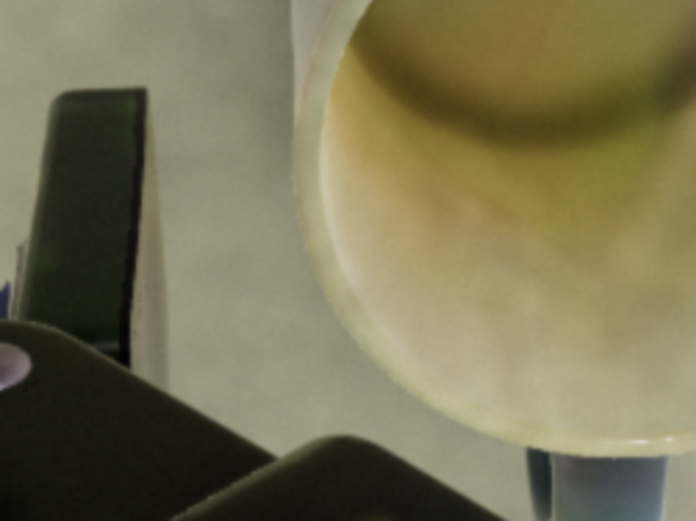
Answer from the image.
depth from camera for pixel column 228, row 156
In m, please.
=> 0.254 metres.
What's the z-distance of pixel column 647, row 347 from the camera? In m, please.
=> 0.209 metres.
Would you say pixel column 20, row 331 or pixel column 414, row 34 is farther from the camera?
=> Pixel column 414, row 34.
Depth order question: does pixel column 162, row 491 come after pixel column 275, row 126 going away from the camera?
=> Nope.
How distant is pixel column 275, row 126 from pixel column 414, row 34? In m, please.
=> 0.022 metres.
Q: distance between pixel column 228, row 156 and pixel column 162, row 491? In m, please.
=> 0.156 metres.
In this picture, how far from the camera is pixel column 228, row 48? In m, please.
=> 0.248 metres.
